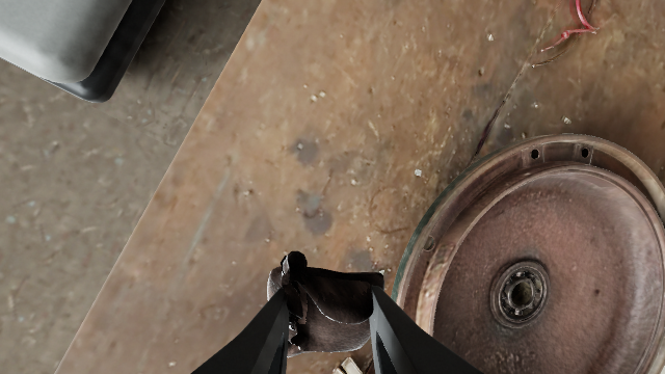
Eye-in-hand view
Find the depth of the spot at (362, 136).
(A) 89 mm
(B) 783 mm
(C) 379 mm
(D) 183 mm

D

How far is the spot at (342, 11) from where the picture was taken?
(A) 170 mm
(B) 53 mm
(C) 79 mm
(D) 116 mm

A

The spot at (341, 113) — depth?
(A) 269 mm
(B) 178 mm

B

Guess how far the spot at (661, 354) is from the lens.
(A) 22 mm
(B) 212 mm
(C) 99 mm
(D) 47 mm

B

Depth reading at the spot at (138, 27)?
(A) 1935 mm
(B) 3820 mm
(C) 980 mm
(D) 496 mm

D

Please determine how far apart the spot at (341, 113) and the spot at (362, 136) are.

18 mm

Camera-to-spot at (508, 126) range?
(A) 216 mm
(B) 123 mm

A

Does the spot at (457, 217) fall at a range of less than 250 mm from the camera?
(A) No
(B) Yes

B

